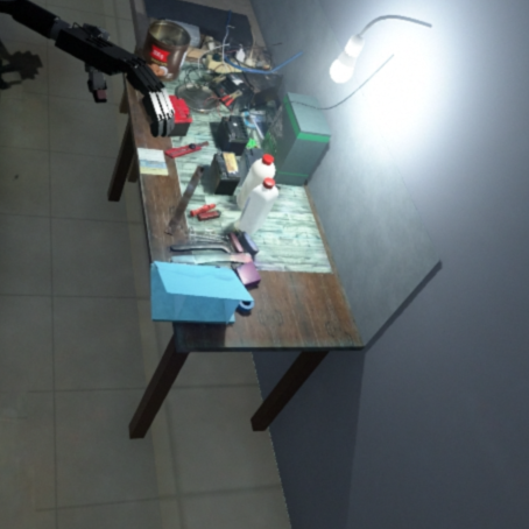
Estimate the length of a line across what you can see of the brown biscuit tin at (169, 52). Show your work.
Real span: about 15.3 cm
Endpoints: (143, 44), (185, 58)
Span in pixels = sqrt((185 - 143)^2 + (58 - 44)^2) = 44 px
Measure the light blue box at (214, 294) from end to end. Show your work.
Real span: about 28.2 cm
Endpoints: (150, 291), (251, 296)
Span in pixels = sqrt((251 - 150)^2 + (296 - 291)^2) = 101 px
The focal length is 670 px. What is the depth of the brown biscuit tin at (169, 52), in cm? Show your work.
Depth = focal length * real span / span in pixels = 670 * 15.3 / 44 = 233.0 cm
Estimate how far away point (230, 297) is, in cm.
173.3
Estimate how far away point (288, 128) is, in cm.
222.6
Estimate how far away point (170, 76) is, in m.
2.460
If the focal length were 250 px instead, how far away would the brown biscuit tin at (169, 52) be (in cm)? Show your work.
Depth = focal length * real span / span in pixels = 250 * 15.3 / 44 = 86.9 cm
